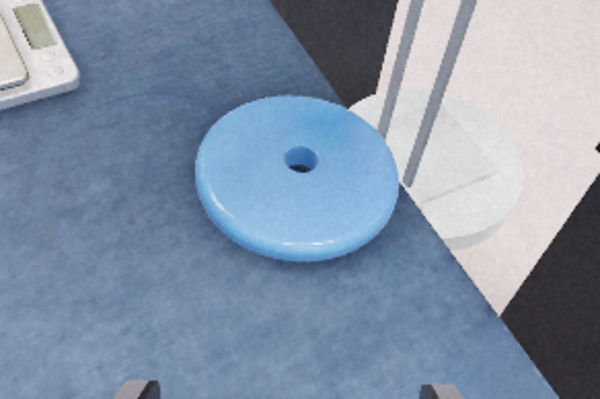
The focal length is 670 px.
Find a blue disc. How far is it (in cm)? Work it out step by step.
Pixel: (303, 229)
Opposite edges: (195, 178), (398, 178)
Size in the image = 398 − 195 = 203 px
True size ≈ 10.5 cm
Depth = focal length × true size / size in the image = 670 × 10.5 / 203 = 34.7 cm
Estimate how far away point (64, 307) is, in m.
0.310
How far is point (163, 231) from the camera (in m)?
0.337
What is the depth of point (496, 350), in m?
0.316
